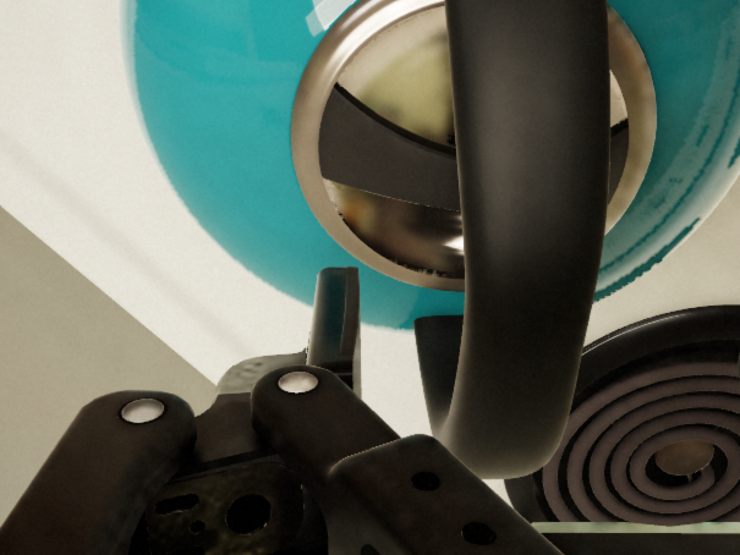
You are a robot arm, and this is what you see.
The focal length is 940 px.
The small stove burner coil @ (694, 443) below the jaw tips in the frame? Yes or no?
yes

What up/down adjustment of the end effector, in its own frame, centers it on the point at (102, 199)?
down: 2.2 in

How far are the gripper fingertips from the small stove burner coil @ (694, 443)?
about 13.3 in

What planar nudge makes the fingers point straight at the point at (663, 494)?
right: 4.7 in, down: 9.1 in

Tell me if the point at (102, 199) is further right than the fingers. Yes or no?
no

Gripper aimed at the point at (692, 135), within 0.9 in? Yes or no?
no

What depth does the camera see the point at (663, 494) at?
about 19.4 in

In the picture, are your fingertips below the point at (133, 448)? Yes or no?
no

